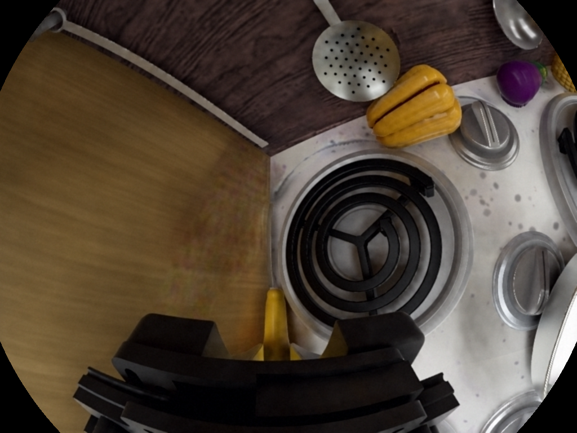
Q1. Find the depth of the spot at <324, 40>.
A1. About 9.8 centimeters

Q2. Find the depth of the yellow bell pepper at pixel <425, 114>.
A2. About 9.5 centimeters

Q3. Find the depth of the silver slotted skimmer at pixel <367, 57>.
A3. About 10.3 centimeters

